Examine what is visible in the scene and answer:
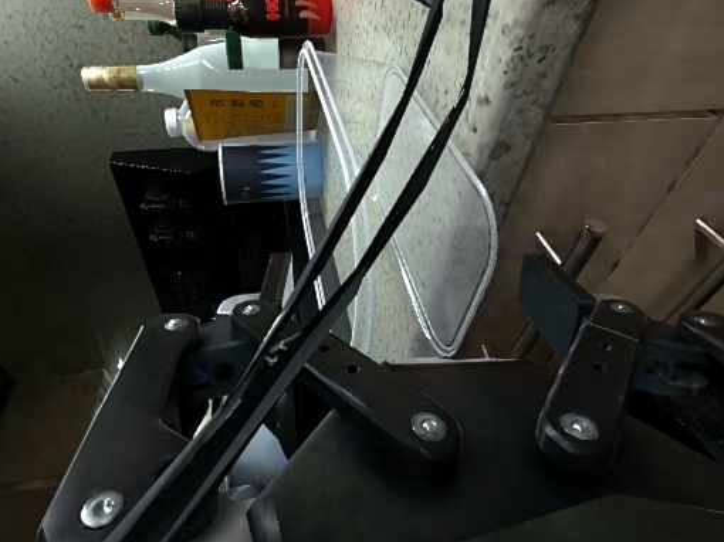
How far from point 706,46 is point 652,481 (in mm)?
222

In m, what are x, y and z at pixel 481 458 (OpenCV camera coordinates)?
(0.020, 0.031, 0.077)

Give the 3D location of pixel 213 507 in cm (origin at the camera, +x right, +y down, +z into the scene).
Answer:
(-2.4, 3.7, 7.0)

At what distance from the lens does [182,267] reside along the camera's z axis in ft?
2.74

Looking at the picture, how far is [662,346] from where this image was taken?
0.12 metres

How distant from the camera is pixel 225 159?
1.757ft

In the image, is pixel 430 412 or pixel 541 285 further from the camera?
pixel 541 285

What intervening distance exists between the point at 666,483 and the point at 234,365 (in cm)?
9.0

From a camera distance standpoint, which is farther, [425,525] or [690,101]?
[690,101]

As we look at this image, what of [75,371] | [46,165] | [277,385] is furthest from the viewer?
[75,371]

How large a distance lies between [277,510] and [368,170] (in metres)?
0.06

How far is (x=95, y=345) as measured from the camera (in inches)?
44.73

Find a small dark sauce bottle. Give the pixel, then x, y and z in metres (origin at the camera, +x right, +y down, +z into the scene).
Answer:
(223, 14), at (-0.139, -0.256, 0.382)

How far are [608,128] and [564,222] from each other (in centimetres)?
6.7

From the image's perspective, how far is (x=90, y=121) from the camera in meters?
0.69

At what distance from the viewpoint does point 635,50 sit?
0.629 feet

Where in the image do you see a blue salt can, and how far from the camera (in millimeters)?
(280, 161), 552 millimeters

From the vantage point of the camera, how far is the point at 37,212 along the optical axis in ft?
2.62

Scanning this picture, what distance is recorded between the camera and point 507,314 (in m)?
0.34
